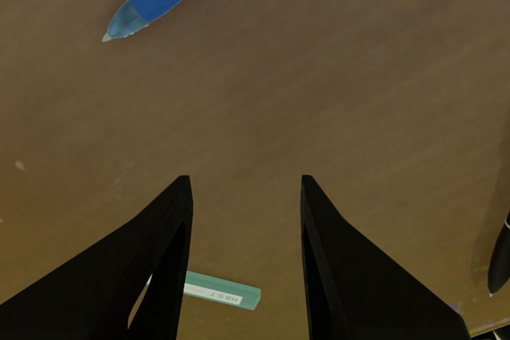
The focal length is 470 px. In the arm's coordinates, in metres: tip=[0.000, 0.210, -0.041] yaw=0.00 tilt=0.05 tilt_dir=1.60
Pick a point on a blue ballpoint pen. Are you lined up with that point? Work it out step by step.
Blue ballpoint pen: pixel (133, 12)
Where the gripper would land: (251, 119)
Offset right in the image: about -0.036 m
Offset up in the image: about 0.047 m
Image right, in the arm's axes = (cos(yaw), sin(yaw)) = (cos(0.00), sin(0.00)) = (1.000, 0.000)
Image up, in the arm's axes = (-sin(yaw), cos(yaw)) = (0.000, 1.000)
Move = offset right * image right + offset up * image up = -0.036 * (1.000, 0.000) + 0.047 * (0.000, 1.000) = (-0.036, 0.047) m
Goal = tip + move = (0.000, 0.210) + (-0.036, 0.047) = (-0.036, 0.257) m
Length of the move = sqrt((-0.036)^2 + 0.047^2) = 0.059 m
Lined up (within 0.02 m)? 0.059 >= 0.02, so no
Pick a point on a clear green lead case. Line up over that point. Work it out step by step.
Clear green lead case: pixel (232, 295)
Where the gripper would land: (251, 119)
Offset right in the image: about -0.012 m
Offset up in the image: about -0.097 m
Image right, in the arm's axes = (cos(yaw), sin(yaw)) = (cos(0.00), sin(0.00)) = (1.000, 0.000)
Image up, in the arm's axes = (-sin(yaw), cos(yaw)) = (0.000, 1.000)
Move = offset right * image right + offset up * image up = -0.012 * (1.000, 0.000) + (-0.097) * (0.000, 1.000) = (-0.012, -0.097) m
Goal = tip + move = (0.000, 0.210) + (-0.012, -0.097) = (-0.012, 0.113) m
Length of the move = sqrt((-0.012)^2 + (-0.097)^2) = 0.098 m
Lined up already (within 0.02 m)? 0.098 >= 0.02, so no
